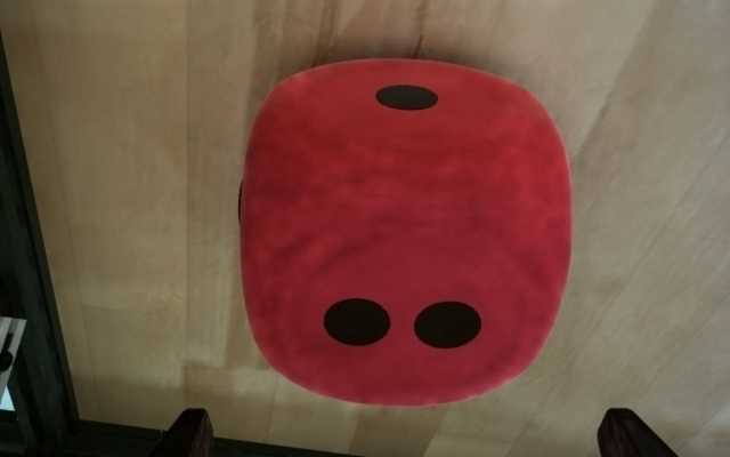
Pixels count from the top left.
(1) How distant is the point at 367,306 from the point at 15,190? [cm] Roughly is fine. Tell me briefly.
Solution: Best guess: 15 cm.
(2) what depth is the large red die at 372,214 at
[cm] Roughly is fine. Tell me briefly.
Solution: 11 cm or so.
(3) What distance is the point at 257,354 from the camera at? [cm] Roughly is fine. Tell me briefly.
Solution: Around 25 cm.
